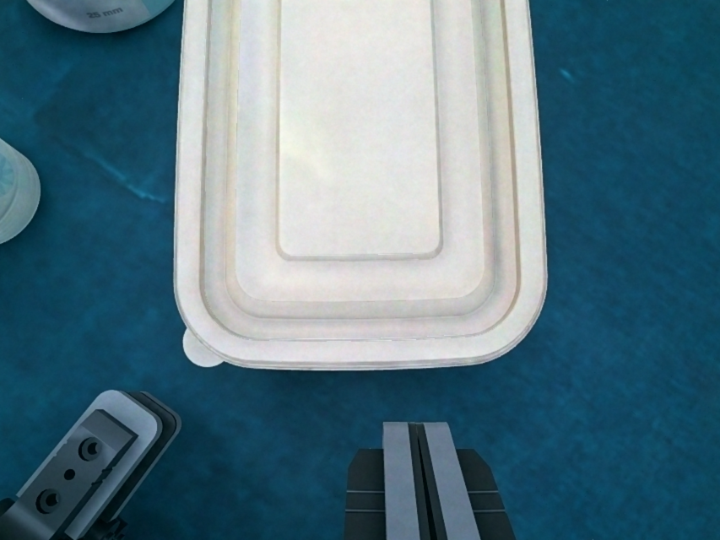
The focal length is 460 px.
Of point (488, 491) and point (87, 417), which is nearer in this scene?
point (488, 491)

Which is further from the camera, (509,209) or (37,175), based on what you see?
(37,175)

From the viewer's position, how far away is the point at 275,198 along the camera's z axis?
159mm

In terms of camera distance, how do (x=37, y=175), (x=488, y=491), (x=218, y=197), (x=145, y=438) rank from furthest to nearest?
(x=37, y=175) → (x=218, y=197) → (x=145, y=438) → (x=488, y=491)

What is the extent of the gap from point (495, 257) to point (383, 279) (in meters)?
0.041

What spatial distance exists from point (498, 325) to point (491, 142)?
0.066 metres

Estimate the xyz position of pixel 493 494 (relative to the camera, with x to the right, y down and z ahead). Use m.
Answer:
(0.024, 0.041, 0.083)

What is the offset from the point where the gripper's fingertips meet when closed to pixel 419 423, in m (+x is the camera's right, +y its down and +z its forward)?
(0.001, -0.011, 0.000)

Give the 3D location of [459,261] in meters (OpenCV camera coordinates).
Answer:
(0.034, -0.003, 0.154)

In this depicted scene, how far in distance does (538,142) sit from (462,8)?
0.183 ft

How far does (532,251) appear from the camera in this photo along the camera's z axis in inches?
6.06

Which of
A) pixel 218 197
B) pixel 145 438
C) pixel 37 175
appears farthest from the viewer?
pixel 37 175

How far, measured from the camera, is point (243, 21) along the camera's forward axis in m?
0.167

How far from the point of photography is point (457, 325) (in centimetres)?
15.6

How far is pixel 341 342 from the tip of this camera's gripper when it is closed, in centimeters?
6.2

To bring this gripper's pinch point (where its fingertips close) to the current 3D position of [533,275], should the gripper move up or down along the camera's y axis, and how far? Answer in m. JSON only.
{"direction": "up", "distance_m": 0.042}

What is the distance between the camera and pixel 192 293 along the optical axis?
154mm

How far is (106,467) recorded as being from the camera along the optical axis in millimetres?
132

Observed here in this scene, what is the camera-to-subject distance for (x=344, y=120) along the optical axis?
0.158 metres

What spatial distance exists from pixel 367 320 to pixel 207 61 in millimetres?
111

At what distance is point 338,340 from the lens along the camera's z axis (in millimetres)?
152

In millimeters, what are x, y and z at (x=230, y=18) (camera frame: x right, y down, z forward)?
(-49, -96, 175)

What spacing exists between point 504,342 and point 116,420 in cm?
12.4

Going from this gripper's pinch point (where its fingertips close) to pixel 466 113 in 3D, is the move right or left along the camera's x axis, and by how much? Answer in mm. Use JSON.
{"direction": "right", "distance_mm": 26}

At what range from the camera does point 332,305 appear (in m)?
0.153

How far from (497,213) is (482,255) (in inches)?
0.74
